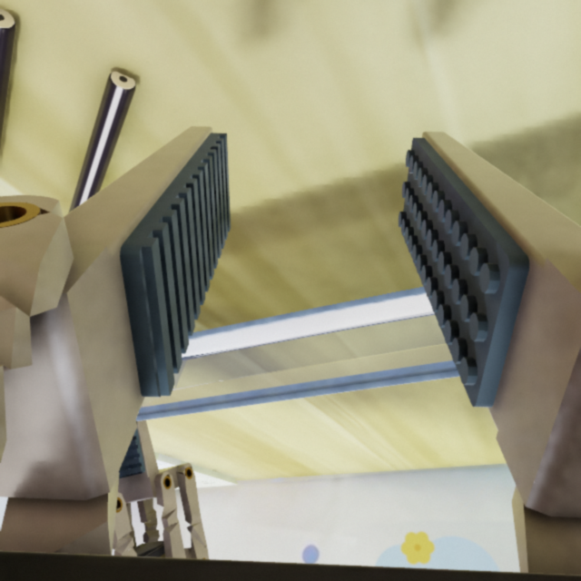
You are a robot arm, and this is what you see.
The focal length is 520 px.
At what distance from the camera does the notebook @ column 204, row 478 appear? Maybe 59.1 cm.
At what distance from the camera does the spot at column 54, row 49 appear? Maybe 13.6 cm.
At what distance from the camera does the black pencil @ column 93, row 175 appear? Maybe 16.7 cm.
At what distance from the camera does the spot at column 174, row 339 appear? Maybe 6.2 cm.
At what distance from the camera does the spot at column 31, row 388 appear? Maybe 4.3 cm.
